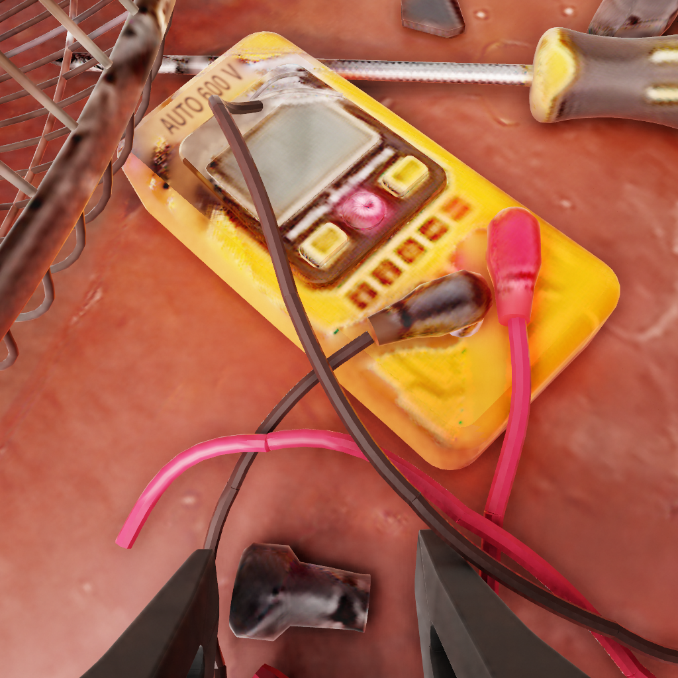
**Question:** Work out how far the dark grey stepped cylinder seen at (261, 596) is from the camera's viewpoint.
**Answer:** The depth of the dark grey stepped cylinder seen at (261, 596) is 0.112 m.

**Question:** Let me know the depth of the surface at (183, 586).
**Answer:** In this image, the depth of the surface at (183, 586) is roughly 0.093 m.

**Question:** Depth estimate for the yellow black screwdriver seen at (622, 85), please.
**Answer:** From the lens, the yellow black screwdriver seen at (622, 85) is about 0.150 m away.

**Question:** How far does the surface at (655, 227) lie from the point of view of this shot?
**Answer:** In camera coordinates, the surface at (655, 227) has a depth of 0.153 m.

